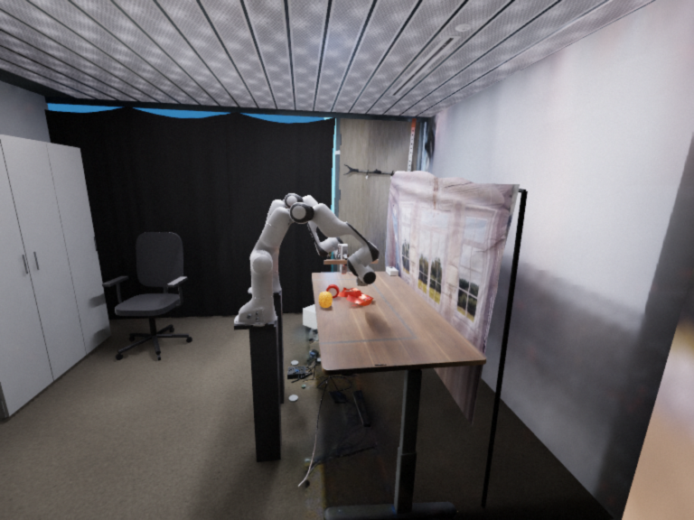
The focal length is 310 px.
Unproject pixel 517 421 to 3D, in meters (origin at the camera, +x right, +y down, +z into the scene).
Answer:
(1.214, 1.149, 2.227)

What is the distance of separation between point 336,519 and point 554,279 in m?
1.798

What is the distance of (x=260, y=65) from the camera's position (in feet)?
7.180

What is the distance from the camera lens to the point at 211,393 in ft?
8.065

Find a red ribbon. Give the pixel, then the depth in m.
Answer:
(351,295), 2.094 m

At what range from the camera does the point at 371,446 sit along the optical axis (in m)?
1.985

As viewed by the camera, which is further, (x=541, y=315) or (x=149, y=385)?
(x=149, y=385)

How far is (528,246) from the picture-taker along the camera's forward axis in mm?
2143

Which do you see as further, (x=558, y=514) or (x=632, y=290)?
(x=558, y=514)

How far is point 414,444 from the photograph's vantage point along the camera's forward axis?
146.5 centimetres

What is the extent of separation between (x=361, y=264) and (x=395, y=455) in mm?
1239

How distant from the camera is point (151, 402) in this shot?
92.27 inches

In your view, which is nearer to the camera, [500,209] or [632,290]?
[500,209]

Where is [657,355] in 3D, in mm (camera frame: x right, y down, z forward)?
(1365, 419, 1374)

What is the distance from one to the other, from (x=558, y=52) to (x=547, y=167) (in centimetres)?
66.7

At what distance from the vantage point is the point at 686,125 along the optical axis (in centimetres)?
125.9

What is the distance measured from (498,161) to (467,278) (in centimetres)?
135.3

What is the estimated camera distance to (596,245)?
1.647 m
